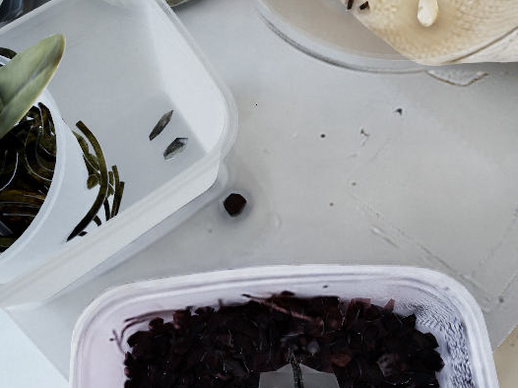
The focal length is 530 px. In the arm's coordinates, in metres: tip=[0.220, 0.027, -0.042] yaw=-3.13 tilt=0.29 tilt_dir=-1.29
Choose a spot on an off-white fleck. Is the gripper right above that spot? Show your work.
Off-white fleck: at (425, 13)
Spot straight below the gripper: (299, 364)
Error right in the image ≈ 0.082 m
Error up in the image ≈ 0.222 m
Image right, in the arm's axes = (cos(yaw), sin(yaw)) = (cos(-3.13), sin(-3.13)) = (-1.000, -0.012)
Image up, in the arm's axes = (-sin(yaw), cos(yaw)) = (0.012, -1.000)
Move = error right × image right + error up × image up = 0.082 × (-1.000, -0.012) + 0.222 × (0.012, -1.000) = (-0.079, -0.223) m
Goal = tip + move = (0.220, 0.027) + (-0.079, -0.223) = (0.141, -0.196) m
Length of the move = √((-0.079)² + (-0.223)²) = 0.237 m
Lined up (within 0.02 m)? 0.237 ≥ 0.02, so no
